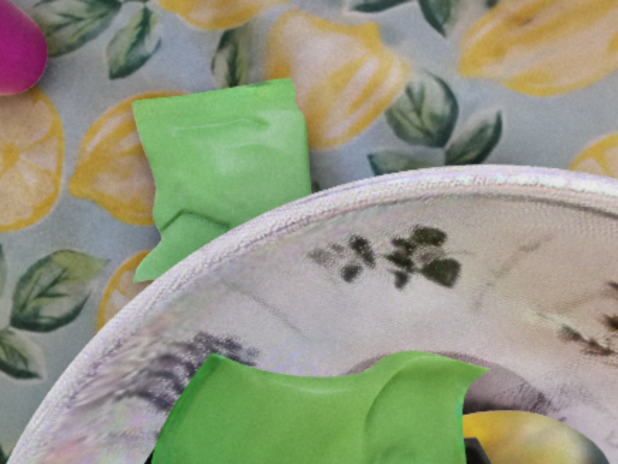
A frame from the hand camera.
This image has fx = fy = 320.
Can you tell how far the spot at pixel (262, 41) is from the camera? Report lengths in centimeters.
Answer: Roughly 15.1 cm.
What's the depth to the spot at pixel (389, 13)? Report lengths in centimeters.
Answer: It's roughly 14.5 cm from the lens.
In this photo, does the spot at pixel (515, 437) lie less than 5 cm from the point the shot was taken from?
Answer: Nope.
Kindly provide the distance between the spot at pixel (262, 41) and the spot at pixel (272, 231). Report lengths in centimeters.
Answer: Roughly 11.0 cm in a straight line.
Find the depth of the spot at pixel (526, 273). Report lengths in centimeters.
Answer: Roughly 12.5 cm.
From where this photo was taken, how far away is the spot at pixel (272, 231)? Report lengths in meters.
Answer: I'd estimate 0.099 m.
